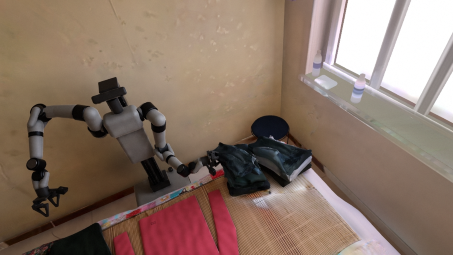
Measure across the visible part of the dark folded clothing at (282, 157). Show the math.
True span ≈ 36.0 cm
Edges: (248, 147), (302, 163)
Span in the image = √((302 − 248)² + (163 − 147)²) = 56 px
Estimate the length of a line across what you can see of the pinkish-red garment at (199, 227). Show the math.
True span ≈ 54.4 cm
Edges: (141, 238), (232, 221)
Span in the image = √((232 − 141)² + (238 − 221)²) = 93 px
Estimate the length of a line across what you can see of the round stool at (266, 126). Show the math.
True span ≈ 34.2 cm
Edges: (251, 124), (289, 131)
Span in the image = √((289 − 251)² + (131 − 124)²) = 39 px
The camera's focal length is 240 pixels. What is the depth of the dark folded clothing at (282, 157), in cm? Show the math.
Distance = focal length × true span / span in the image = 240 × 36.0 / 56 = 154.3 cm
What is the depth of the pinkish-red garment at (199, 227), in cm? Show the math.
Distance = focal length × true span / span in the image = 240 × 54.4 / 93 = 140.4 cm
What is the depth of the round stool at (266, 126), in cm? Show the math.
Distance = focal length × true span / span in the image = 240 × 34.2 / 39 = 210.5 cm
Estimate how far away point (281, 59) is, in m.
2.16
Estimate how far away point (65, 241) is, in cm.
139.8
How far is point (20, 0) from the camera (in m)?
1.22
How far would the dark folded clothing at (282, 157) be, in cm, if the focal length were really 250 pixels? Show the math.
Distance = focal length × true span / span in the image = 250 × 36.0 / 56 = 160.7 cm
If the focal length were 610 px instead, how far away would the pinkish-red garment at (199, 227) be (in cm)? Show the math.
Distance = focal length × true span / span in the image = 610 × 54.4 / 93 = 356.8 cm
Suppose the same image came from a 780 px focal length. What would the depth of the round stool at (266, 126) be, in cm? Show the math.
Distance = focal length × true span / span in the image = 780 × 34.2 / 39 = 684.0 cm
